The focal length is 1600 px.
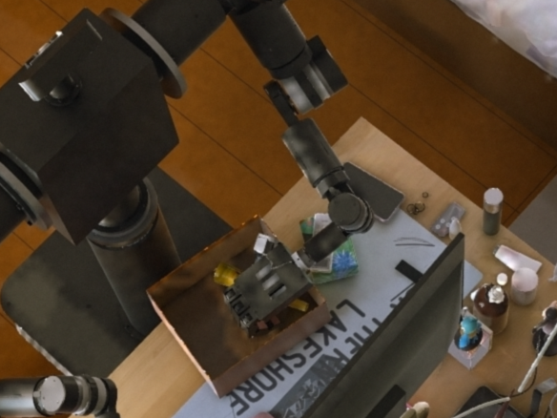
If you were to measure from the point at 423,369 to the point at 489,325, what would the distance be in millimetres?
437

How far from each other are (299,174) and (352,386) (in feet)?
5.65

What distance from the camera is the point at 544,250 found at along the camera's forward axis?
374.3cm

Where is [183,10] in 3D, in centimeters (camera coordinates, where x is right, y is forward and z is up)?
(-17.6, 297.5, 37.0)

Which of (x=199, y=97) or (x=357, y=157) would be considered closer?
(x=357, y=157)

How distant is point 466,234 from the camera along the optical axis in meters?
3.52

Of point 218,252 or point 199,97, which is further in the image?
point 199,97

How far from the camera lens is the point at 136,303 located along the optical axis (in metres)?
3.64

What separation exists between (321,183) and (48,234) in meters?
1.40

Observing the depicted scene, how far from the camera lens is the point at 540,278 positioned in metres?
3.46

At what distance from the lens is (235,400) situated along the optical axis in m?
3.41

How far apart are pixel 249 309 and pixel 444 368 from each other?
44.3cm

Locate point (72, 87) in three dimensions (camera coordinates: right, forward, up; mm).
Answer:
(-368, 2848, 216)

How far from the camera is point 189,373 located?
11.317ft

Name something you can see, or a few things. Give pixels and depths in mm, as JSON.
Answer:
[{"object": "dark lotion bottle", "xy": [487, 224], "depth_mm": 3461}, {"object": "green tissue pack", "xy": [347, 267], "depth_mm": 3455}]

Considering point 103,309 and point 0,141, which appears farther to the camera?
point 103,309

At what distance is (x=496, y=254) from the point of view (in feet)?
11.40

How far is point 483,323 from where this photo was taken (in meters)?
3.32
